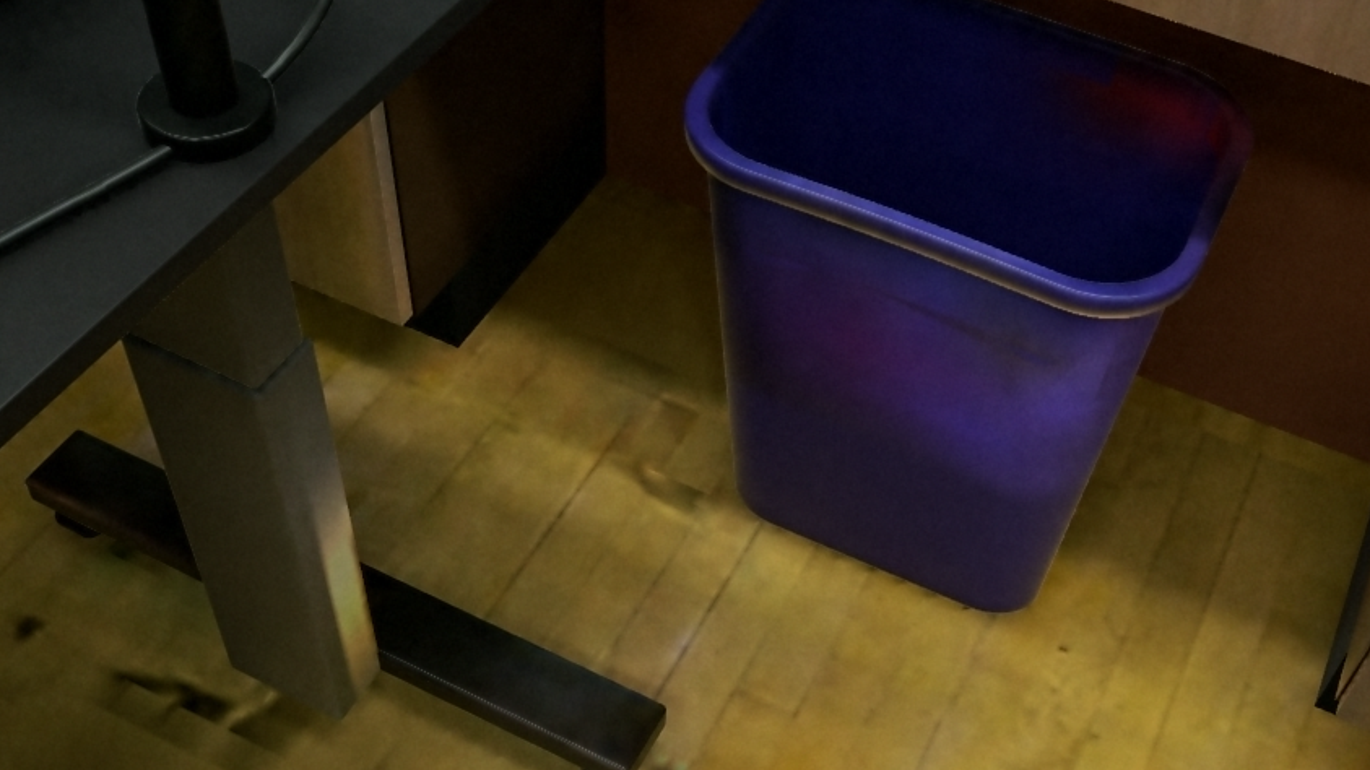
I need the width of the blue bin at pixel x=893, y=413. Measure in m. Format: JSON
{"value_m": 0.34}

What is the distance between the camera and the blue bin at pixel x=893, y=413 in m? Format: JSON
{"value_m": 1.33}

